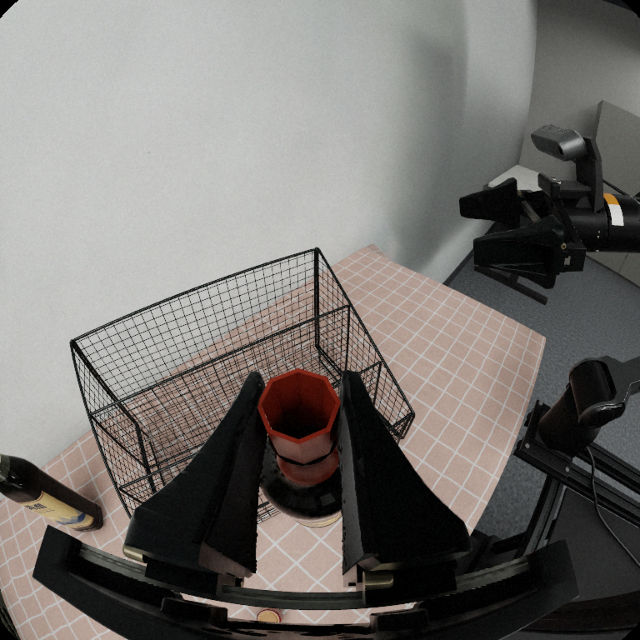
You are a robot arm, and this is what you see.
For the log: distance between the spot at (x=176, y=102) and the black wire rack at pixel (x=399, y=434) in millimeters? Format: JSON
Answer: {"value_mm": 559}
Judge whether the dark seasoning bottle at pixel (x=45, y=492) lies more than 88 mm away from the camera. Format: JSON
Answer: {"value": true}
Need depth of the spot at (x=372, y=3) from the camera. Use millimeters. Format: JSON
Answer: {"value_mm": 416}
